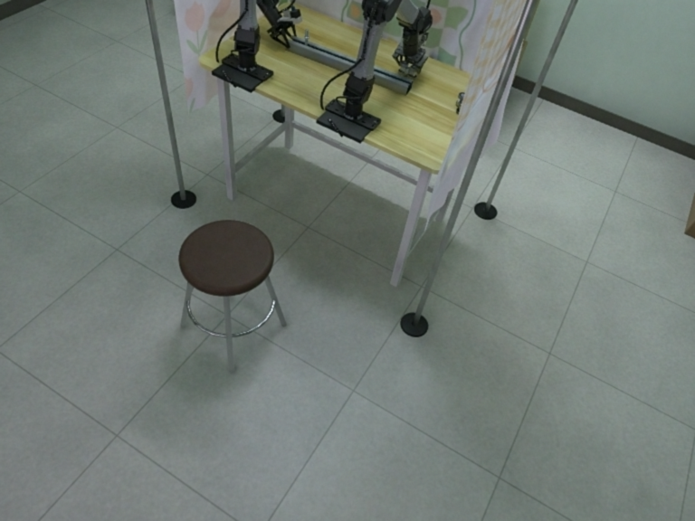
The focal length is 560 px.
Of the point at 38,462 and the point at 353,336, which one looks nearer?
the point at 38,462

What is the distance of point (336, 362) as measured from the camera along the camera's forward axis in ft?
7.17

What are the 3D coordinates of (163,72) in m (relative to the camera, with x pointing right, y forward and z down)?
(-0.699, 2.109, -0.713)

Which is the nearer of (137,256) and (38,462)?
(38,462)

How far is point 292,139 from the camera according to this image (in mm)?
2930

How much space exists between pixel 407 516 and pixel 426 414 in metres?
0.37

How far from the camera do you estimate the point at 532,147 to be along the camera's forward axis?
3.18m

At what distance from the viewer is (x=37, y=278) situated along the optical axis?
228.7 centimetres

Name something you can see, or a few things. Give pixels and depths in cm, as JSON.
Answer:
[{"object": "metal rail", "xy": [304, 51], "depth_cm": 216.0}, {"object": "stool", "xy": [204, 260], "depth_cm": 185.1}]

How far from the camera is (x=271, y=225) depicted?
2601mm

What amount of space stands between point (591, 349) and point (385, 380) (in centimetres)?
90.8

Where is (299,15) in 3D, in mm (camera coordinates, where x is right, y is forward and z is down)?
(-183, 2095, -923)

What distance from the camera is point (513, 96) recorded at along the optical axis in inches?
137.53

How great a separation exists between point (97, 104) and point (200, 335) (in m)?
1.61

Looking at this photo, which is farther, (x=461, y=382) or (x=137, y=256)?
(x=137, y=256)

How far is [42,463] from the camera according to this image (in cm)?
183.6

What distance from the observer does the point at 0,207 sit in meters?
2.50

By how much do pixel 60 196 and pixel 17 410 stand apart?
1.05 metres
